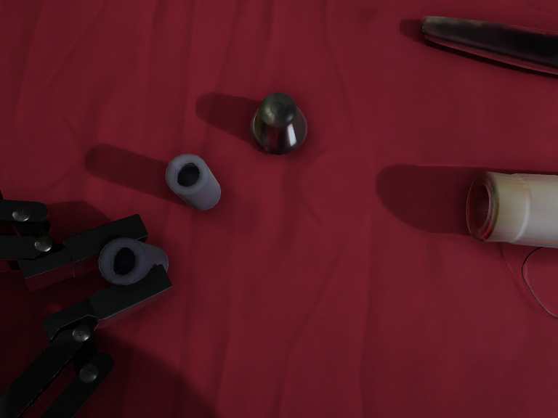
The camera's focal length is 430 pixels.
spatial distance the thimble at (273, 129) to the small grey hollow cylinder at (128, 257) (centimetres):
5.8
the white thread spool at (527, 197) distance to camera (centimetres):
12.2
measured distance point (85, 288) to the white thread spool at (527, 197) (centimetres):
13.8
